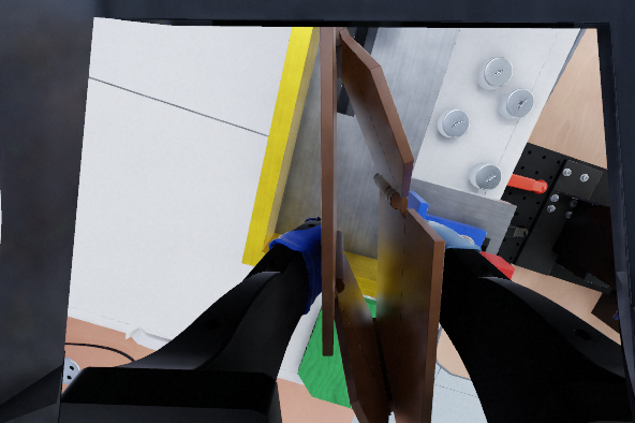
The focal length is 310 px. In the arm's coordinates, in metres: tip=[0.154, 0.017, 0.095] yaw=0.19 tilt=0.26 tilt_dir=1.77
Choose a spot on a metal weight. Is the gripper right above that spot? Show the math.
Metal weight: at (489, 172)
Going straight down, the gripper lands at: (354, 185)
Offset right in the image ~ 0.123 m
Offset up in the image ~ 0.006 m
Image right, in the arm's axes = (cos(yaw), sin(yaw)) = (cos(0.19), sin(0.19)) = (0.982, 0.189)
Image up, in the arm's axes = (-sin(yaw), cos(yaw)) = (-0.189, 0.982)
Move = offset right * image right + offset up * image up = 0.123 * (0.982, 0.189) + 0.006 * (-0.189, 0.982) = (0.120, 0.029) m
Goal = tip + move = (0.154, 0.017) + (0.120, 0.029) = (0.274, 0.046) m
Length of the move = sqrt(0.120**2 + 0.029**2) = 0.123 m
Lined up (within 0.02 m)? 0.123 >= 0.02, so no
